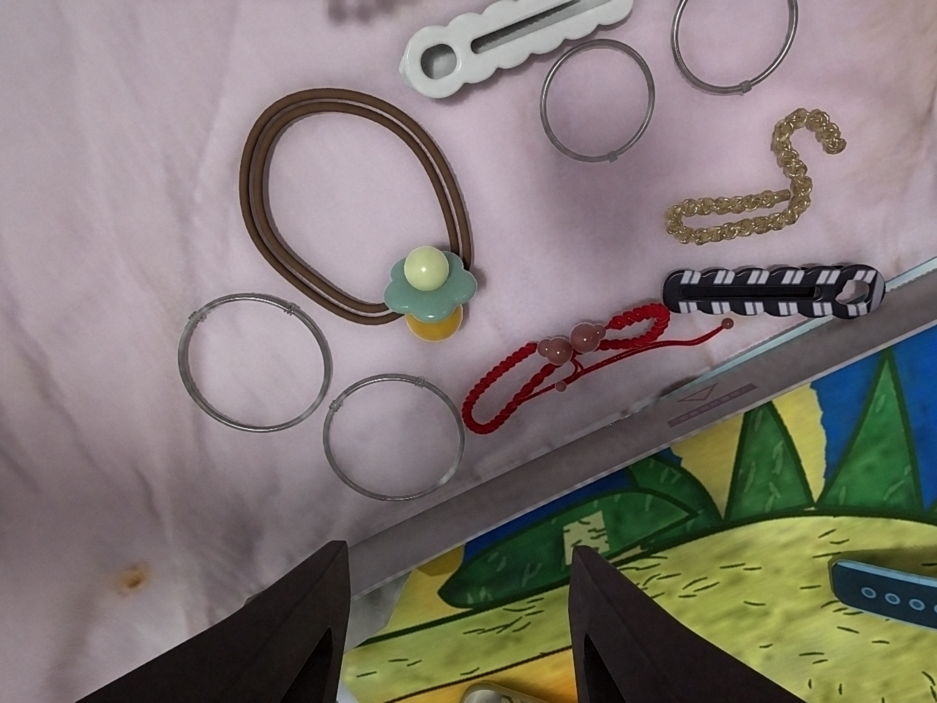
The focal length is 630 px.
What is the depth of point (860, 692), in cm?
22.8
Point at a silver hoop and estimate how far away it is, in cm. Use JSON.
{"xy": [676, 53], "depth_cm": 16.3}
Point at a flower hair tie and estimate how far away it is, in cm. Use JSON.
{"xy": [435, 315], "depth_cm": 16.2}
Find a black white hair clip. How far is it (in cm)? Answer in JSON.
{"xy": [712, 289], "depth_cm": 18.6}
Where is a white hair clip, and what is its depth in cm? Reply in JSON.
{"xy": [468, 60], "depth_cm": 15.3}
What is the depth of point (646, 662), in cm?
6.9
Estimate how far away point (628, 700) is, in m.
0.075
